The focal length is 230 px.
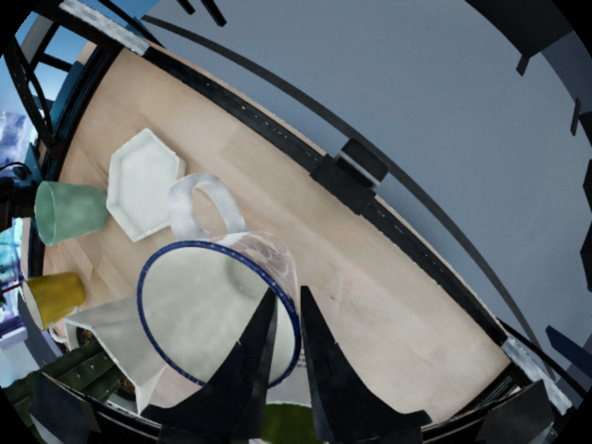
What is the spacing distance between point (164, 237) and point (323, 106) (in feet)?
2.919

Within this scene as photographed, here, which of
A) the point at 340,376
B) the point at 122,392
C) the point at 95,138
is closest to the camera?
the point at 340,376

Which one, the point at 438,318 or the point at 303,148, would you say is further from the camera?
the point at 438,318

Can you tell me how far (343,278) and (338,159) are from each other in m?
0.126

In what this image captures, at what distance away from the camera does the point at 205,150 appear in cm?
24.2

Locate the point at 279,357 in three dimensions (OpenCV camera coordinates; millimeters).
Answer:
(-8, 71, 107)

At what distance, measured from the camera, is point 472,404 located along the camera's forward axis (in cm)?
23.4

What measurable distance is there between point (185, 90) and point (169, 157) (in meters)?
0.090

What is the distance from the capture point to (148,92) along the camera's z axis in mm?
243

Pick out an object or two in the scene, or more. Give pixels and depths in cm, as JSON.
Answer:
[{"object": "green coffee mug", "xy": [55, 202], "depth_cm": 17.0}]

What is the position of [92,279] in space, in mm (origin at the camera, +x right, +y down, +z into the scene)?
(-357, 102, 291)

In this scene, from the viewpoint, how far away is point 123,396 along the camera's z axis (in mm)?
182

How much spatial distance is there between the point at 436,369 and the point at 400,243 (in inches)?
8.39

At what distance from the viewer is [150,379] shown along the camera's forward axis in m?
0.174

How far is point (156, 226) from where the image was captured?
0.254 meters

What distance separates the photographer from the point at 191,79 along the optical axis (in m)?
0.219

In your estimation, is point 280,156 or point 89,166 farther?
point 89,166

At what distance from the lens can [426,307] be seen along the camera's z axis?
0.234m
